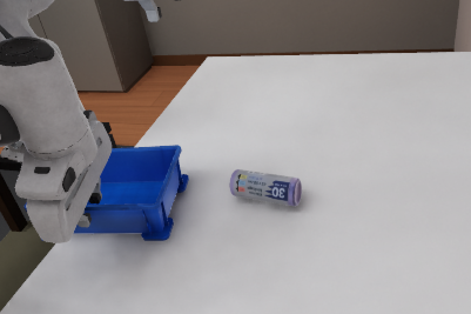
Query: width of the purple cylinder?
Result: 4.6 cm
Query: Depth estimate for the purple cylinder, please.
Result: 74.3 cm
